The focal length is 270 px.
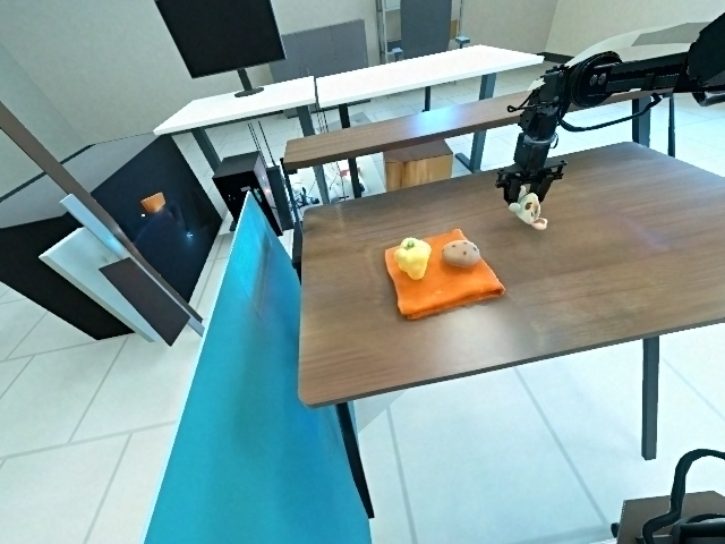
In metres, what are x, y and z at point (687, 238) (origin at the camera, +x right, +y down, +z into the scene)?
(0.494, -0.051, 0.405)

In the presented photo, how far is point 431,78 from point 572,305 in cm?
141.9

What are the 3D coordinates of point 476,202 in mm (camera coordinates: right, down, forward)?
(235, -144, 549)

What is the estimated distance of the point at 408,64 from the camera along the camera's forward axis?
1709 millimetres

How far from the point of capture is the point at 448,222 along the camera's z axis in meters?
0.515

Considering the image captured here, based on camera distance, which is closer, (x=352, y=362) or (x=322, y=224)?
(x=352, y=362)

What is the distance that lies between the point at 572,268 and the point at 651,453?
830 mm

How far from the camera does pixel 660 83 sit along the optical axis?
0.666ft

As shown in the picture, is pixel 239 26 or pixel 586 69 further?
pixel 239 26

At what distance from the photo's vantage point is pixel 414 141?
50.9cm

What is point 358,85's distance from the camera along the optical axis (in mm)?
1471

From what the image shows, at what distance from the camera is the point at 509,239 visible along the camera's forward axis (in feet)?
1.504

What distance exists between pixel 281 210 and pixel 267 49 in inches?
61.87

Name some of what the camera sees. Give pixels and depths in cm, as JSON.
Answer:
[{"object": "yellow bell pepper toy", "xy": [412, 248], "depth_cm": 37.7}]

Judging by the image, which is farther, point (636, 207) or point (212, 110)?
point (212, 110)

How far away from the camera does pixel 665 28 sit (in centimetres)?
20.0

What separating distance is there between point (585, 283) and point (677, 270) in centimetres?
12.5

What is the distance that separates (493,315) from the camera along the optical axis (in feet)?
1.182
